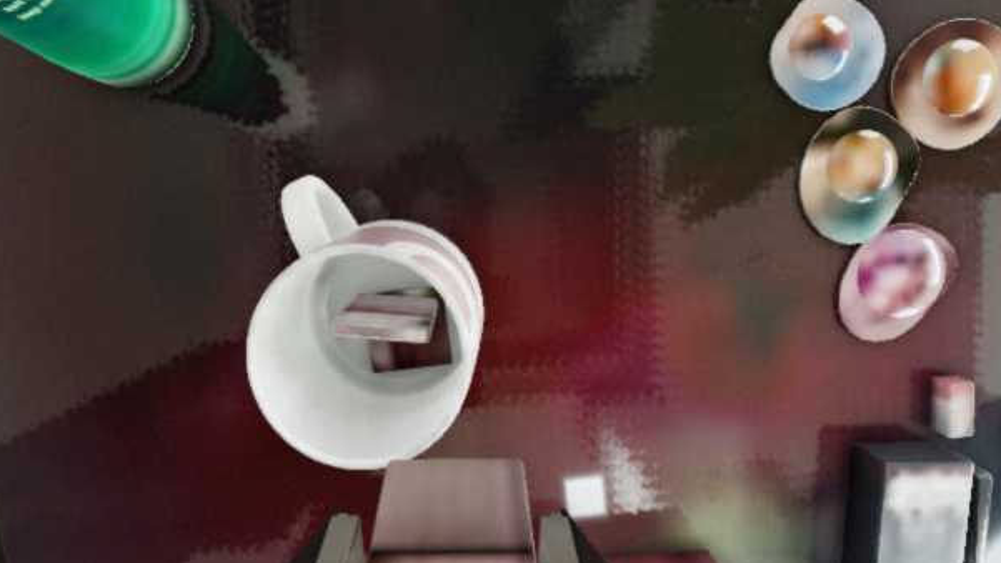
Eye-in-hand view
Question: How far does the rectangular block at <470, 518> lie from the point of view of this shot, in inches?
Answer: about 4.8 inches

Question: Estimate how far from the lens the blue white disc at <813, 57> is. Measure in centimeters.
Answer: about 23.5 centimeters

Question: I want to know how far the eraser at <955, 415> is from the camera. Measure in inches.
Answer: about 9.7 inches

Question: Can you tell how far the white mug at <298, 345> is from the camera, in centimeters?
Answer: about 21.3 centimeters

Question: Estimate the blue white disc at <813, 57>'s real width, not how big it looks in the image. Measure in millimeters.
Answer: about 59 millimeters

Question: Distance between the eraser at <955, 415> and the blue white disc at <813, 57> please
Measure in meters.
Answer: about 0.216 meters

